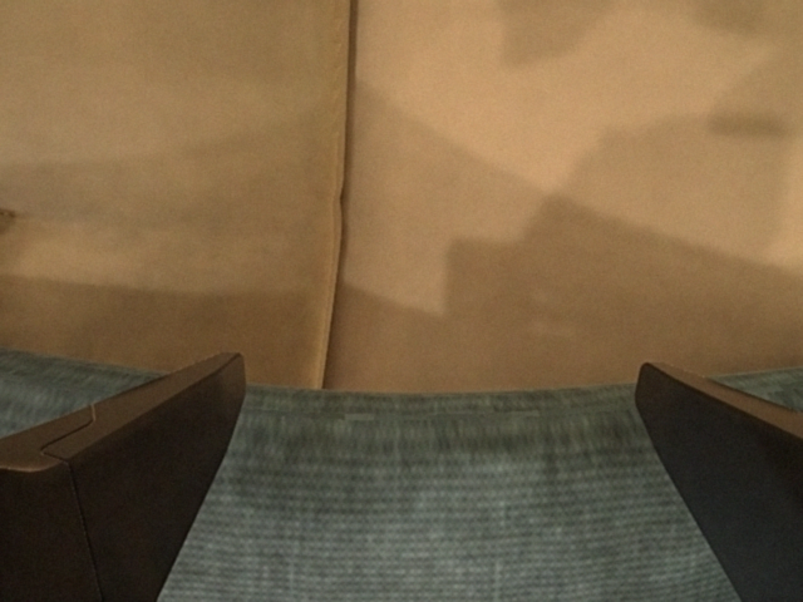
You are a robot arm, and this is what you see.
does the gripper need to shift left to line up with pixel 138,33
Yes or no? yes
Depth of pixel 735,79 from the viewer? approximately 18 centimetres
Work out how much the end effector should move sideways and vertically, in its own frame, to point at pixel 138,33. left by 11 centimetres, up by 9 centimetres
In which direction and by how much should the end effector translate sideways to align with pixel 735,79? right by 11 centimetres
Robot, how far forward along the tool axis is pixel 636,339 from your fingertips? approximately 11 centimetres
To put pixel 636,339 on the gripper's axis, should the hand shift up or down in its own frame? down
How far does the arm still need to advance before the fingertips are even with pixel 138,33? approximately 11 centimetres
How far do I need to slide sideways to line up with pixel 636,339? right by 10 centimetres
